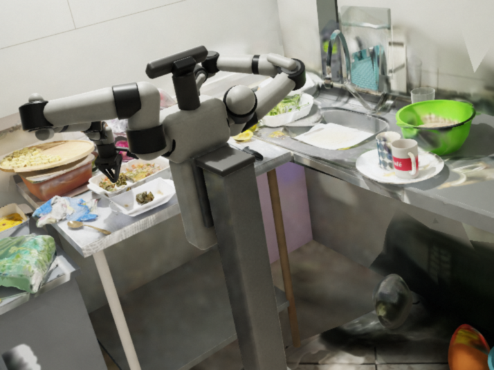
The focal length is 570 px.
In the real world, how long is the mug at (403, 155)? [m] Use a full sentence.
Measured end to end, the mug at (403, 155) is approximately 0.13 m.
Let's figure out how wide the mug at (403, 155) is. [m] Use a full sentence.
The real width of the mug at (403, 155) is roughly 0.08 m.
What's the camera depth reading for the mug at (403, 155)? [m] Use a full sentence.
Along the camera's viewing axis, the mug at (403, 155) is 1.79 m out.
